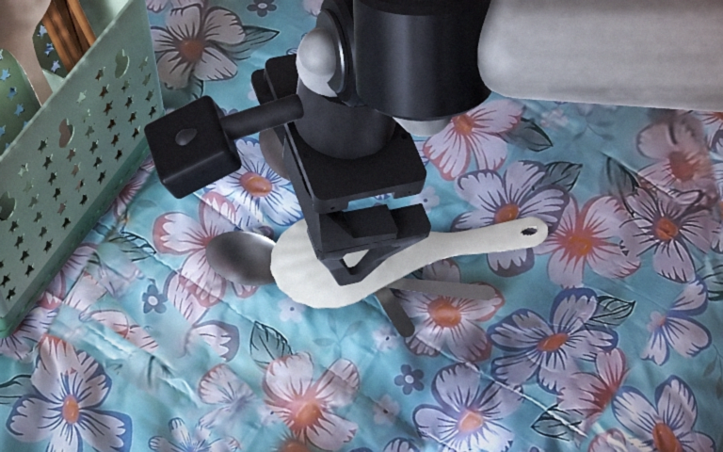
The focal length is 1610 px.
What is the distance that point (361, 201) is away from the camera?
1.046 meters

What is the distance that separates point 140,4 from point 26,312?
0.205 m

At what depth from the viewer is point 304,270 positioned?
1.003 m

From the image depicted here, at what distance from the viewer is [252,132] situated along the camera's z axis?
2.842ft

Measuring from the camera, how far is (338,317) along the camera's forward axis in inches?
39.53

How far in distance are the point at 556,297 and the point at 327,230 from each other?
0.204 meters

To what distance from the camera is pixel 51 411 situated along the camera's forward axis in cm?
96.5

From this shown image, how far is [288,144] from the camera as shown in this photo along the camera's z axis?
35.02 inches

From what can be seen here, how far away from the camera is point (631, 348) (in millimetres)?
976

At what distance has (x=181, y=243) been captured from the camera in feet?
3.377

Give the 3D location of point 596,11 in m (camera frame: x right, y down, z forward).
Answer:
(0.103, -0.094, 0.708)

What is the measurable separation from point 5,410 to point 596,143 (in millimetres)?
417

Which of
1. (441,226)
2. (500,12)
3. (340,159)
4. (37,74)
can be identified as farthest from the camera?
(441,226)

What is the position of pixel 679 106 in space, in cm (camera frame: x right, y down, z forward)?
(14.3, -5.4, 72.5)

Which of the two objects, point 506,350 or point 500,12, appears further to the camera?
point 506,350

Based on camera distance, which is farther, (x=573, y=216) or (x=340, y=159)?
(x=573, y=216)

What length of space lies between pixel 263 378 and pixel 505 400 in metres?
0.148
